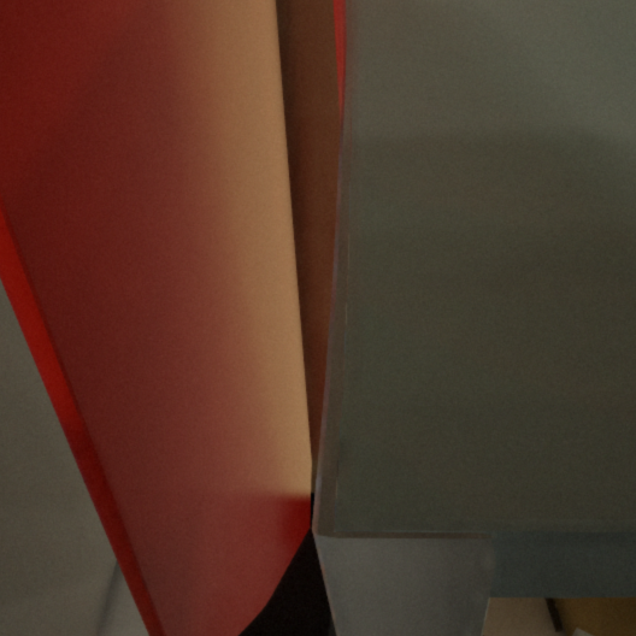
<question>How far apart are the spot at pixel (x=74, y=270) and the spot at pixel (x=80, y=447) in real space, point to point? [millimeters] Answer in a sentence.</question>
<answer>The distance of the spot at pixel (x=74, y=270) from the spot at pixel (x=80, y=447) is about 18 mm.</answer>
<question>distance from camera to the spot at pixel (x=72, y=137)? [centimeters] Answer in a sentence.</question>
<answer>The range from the camera to the spot at pixel (x=72, y=137) is 6.7 cm.</answer>
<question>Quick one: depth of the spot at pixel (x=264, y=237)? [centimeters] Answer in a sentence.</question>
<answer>The spot at pixel (x=264, y=237) is at a depth of 22.7 cm.</answer>
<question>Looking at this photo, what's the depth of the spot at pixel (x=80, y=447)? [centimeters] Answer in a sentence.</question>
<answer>Along the camera's viewing axis, the spot at pixel (x=80, y=447) is 7.2 cm out.</answer>
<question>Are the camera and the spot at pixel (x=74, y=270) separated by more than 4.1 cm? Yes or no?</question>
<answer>Yes</answer>
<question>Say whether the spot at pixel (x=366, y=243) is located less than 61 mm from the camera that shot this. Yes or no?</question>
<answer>Yes</answer>
